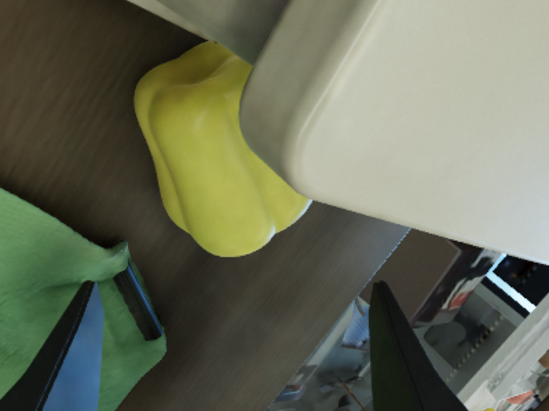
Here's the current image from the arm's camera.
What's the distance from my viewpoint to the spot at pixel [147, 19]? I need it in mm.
148
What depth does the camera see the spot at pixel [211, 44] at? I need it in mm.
154
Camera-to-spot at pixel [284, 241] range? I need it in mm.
248
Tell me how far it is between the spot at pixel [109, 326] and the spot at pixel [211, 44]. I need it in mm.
114
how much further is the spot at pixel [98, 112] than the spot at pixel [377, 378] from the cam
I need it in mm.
32
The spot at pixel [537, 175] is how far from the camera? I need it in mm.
77
